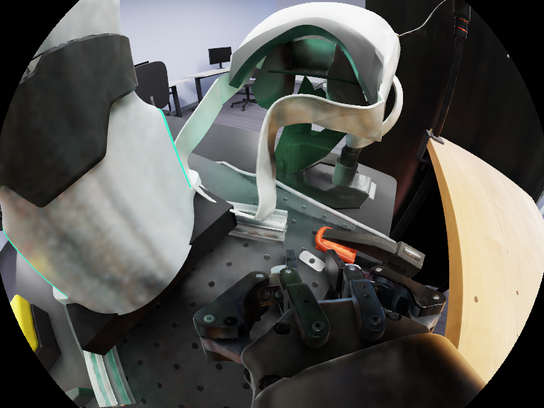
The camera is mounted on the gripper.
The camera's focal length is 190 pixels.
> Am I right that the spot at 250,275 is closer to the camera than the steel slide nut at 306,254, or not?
Yep.
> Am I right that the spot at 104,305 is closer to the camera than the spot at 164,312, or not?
Yep.
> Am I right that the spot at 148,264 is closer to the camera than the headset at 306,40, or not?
Yep.
